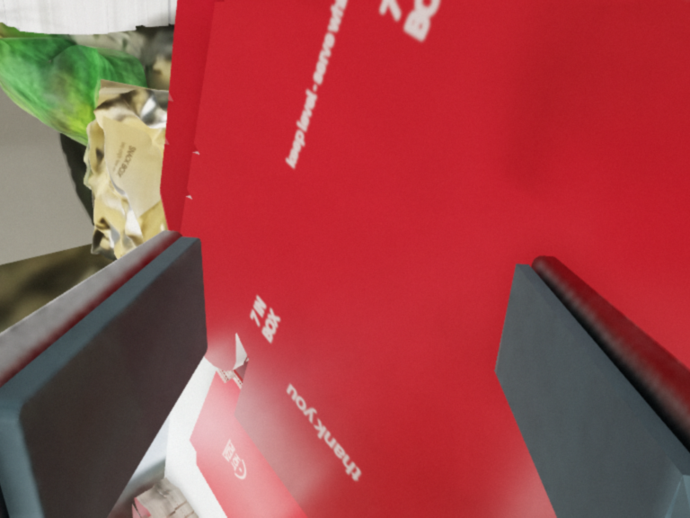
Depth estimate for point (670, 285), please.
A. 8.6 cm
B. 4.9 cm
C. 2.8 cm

A

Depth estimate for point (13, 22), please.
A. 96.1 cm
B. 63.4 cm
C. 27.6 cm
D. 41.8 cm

B

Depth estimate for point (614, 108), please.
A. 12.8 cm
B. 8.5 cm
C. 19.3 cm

B

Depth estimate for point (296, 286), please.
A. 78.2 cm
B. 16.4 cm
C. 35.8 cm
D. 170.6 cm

B

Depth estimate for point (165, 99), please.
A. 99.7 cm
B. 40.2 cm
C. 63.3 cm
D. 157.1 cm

C

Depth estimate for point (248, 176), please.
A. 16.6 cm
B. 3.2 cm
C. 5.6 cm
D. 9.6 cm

A

